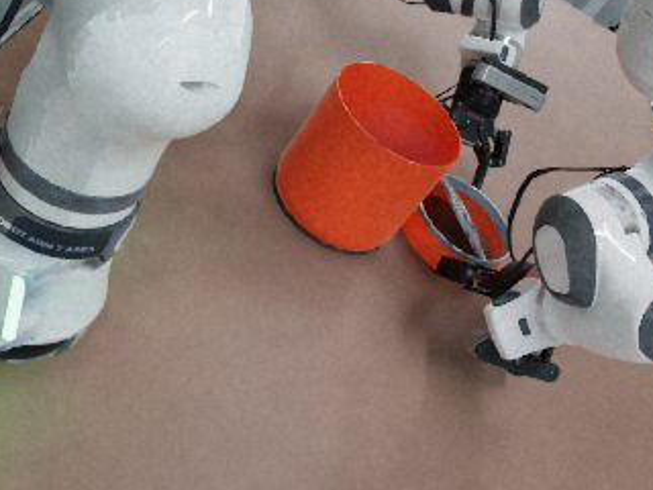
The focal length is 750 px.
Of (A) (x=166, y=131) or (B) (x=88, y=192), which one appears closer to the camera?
(A) (x=166, y=131)

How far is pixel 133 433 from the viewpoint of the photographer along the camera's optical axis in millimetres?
669

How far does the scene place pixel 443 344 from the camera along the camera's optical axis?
0.95m

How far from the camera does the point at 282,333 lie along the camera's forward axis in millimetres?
828

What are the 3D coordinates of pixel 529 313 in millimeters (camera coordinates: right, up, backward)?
(220, -74, -813)

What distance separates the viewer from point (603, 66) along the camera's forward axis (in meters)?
1.93

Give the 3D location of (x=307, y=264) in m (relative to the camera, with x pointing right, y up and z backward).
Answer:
(-0.024, -0.024, -0.916)

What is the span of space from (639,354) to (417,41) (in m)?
0.92

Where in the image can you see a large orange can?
(360, 184)

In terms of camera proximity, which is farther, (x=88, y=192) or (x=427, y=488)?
(x=427, y=488)

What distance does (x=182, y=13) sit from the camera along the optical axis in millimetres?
369

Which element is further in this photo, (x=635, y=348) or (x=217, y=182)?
(x=217, y=182)

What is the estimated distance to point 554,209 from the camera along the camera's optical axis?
72.8 centimetres

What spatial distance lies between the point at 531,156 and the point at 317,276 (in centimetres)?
66.5

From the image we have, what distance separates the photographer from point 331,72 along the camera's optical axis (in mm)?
1228

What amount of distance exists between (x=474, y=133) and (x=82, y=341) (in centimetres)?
69.1

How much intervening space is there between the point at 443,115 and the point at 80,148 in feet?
1.89

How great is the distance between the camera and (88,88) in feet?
1.27
